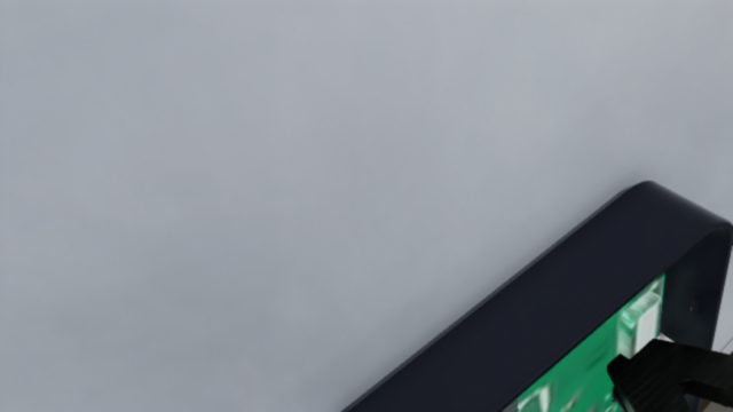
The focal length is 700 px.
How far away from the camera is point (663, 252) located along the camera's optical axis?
0.394ft

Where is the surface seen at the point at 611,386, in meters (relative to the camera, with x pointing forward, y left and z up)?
(0.162, -0.057, -0.042)

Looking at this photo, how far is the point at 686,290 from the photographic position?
0.149 meters

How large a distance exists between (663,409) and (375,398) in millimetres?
67

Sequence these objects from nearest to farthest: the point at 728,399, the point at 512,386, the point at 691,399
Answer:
the point at 512,386 < the point at 728,399 < the point at 691,399

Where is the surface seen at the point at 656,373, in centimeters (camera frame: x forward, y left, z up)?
(14.9, -6.2, -3.6)

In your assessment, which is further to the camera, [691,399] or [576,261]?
[691,399]

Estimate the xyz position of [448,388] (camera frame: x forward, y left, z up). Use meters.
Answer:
(0.111, -0.013, -0.029)

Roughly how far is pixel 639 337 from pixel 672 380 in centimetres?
1.1

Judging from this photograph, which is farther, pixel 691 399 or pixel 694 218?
pixel 691 399

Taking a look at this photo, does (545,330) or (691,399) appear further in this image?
(691,399)

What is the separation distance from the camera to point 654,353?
0.153 m

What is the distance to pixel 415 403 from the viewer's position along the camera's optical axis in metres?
0.110

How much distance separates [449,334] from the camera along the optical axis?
118 mm

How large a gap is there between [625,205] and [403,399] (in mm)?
55

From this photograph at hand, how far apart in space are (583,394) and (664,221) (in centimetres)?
4.9

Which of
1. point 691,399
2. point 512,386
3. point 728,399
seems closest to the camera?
point 512,386

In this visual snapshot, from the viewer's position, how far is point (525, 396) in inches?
5.40

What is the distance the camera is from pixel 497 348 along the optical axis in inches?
4.49

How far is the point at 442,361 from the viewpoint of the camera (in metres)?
0.115

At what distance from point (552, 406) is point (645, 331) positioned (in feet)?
0.086

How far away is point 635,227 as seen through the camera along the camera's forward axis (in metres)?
0.125
